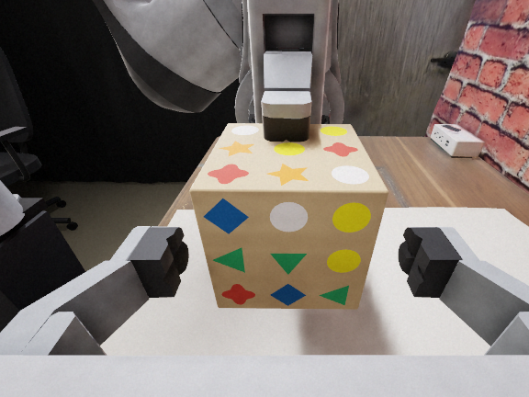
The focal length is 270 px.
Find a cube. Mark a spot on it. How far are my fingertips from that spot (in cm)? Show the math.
Where the fingertips would meet: at (293, 238), depth ≈ 9.7 cm
Cube: at (313, 239), depth ≈ 8.1 cm
Forward = object depth - fingertip depth = 8.1 - 9.7 = -1.6 cm
Right of the fingertips ≈ 0.6 cm
Down from the fingertips ≈ -0.2 cm
Distance = √(forward² + right² + down²) = √((-1.6)² + 0.6² + (-0.2)²) = 1.7 cm
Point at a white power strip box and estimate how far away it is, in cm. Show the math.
Position in the image: (459, 137)
Opposite edges: (433, 127), (478, 156)
Size in the image = √((478 - 433)² + (156 - 127)²) = 54 px
True size ≈ 15.2 cm
Distance from the camera = focal length · true size / size in the image = 270 · 15.2 / 54 = 76.0 cm
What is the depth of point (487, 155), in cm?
70.0
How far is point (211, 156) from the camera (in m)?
0.088
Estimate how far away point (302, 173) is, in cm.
7.9
